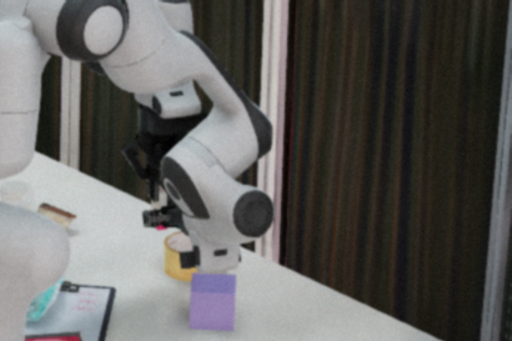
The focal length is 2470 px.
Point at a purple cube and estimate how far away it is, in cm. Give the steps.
Pixel: (206, 314)
Opposite edges: (211, 329), (213, 273)
Span in the image = √((213 − 211)² + (329 − 273)²) = 56 px
Actual span ≈ 9.0 cm
Depth = focal length × actual span ÷ span in the image = 2470 × 9.0 ÷ 56 = 397.0 cm
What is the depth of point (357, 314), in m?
3.941
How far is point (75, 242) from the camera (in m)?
4.146
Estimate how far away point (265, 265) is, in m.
4.083
